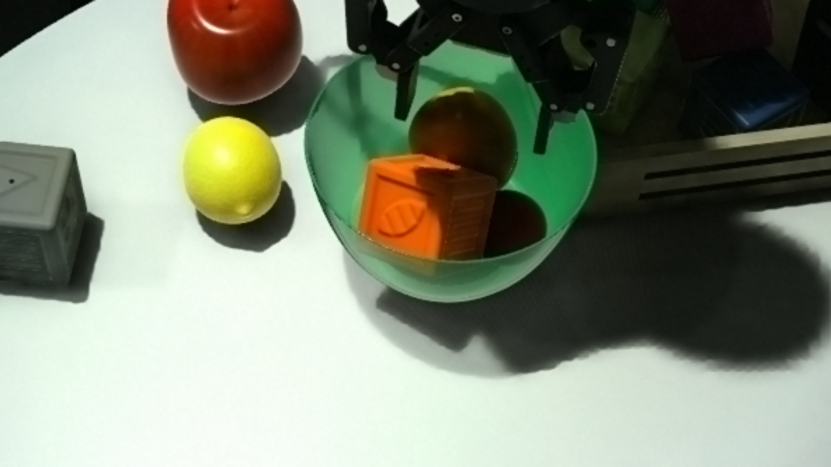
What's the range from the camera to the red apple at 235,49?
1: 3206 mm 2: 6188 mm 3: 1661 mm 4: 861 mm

4

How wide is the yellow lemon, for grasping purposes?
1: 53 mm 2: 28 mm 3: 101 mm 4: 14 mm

1

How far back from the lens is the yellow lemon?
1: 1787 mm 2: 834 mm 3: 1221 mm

2

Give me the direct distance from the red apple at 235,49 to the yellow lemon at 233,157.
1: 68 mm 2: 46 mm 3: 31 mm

1

